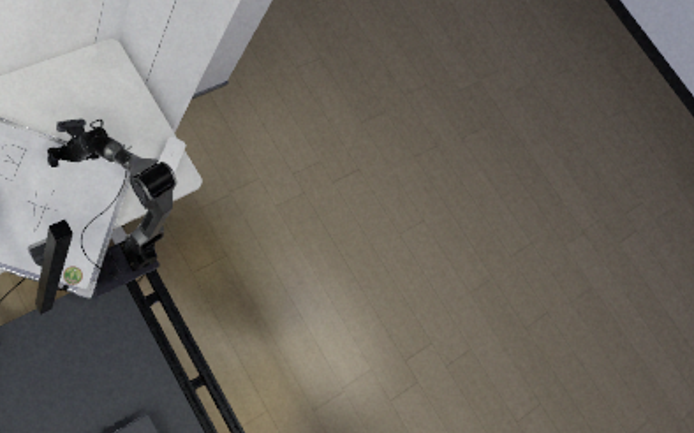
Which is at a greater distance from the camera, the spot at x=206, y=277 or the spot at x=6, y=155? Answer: the spot at x=206, y=277
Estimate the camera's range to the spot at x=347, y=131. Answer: around 3.41 meters
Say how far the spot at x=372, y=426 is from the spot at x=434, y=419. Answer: around 0.30 meters
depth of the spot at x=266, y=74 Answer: around 3.32 meters
